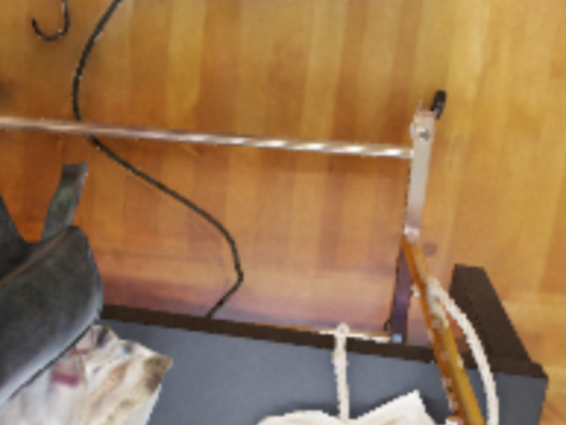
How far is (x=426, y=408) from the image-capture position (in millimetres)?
1051

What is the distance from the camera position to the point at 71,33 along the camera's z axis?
4.684ft

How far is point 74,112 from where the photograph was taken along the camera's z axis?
1.440m

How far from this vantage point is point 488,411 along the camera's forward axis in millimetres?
1049

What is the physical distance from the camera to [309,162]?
1.453 meters

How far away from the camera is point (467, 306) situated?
130.4 cm

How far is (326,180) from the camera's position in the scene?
145.8 cm

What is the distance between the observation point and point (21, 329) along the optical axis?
24.56 inches

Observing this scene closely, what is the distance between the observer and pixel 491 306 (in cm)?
128.5
